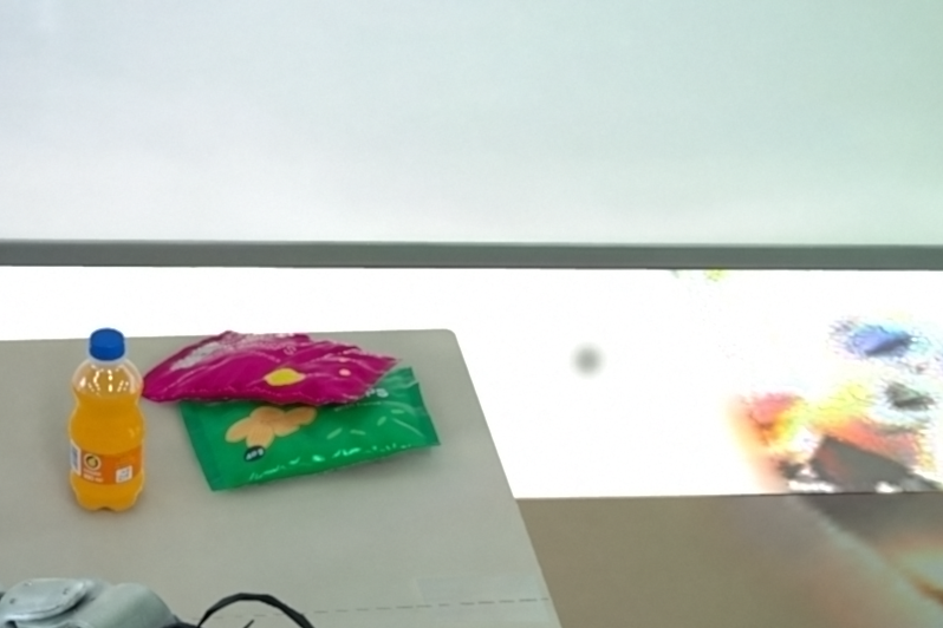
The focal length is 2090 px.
1. Width of the orange drink bottle near x=116, y=443 please. (Unit: metres)
0.06 meters
2. please estimate depth for the orange drink bottle near x=116, y=443
(Unit: metres)
1.67 meters
